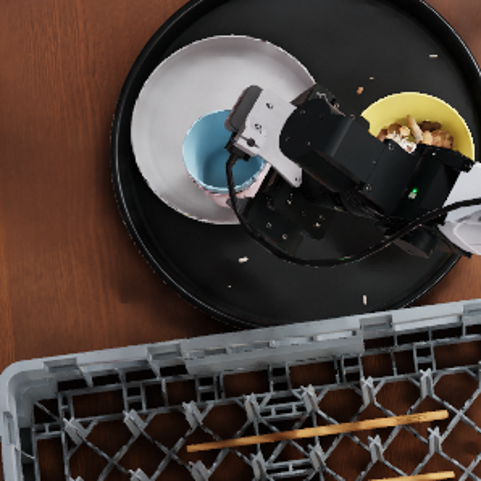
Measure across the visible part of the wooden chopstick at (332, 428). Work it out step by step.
Actual span ≈ 23.6 cm
Endpoints: (187, 448), (446, 414)
Span in the image = √((446 − 187)² + (448 − 414)²) = 261 px
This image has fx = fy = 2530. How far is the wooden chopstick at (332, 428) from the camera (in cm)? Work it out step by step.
Distance from the camera = focal length × actual span / span in the image = 2530 × 23.6 / 261 = 228.8 cm
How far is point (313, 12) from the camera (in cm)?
242.7
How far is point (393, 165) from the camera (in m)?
2.07
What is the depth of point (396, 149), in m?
2.07
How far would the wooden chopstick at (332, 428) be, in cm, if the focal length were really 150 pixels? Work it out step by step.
Distance from the camera = focal length × actual span / span in the image = 150 × 23.6 / 261 = 13.6 cm
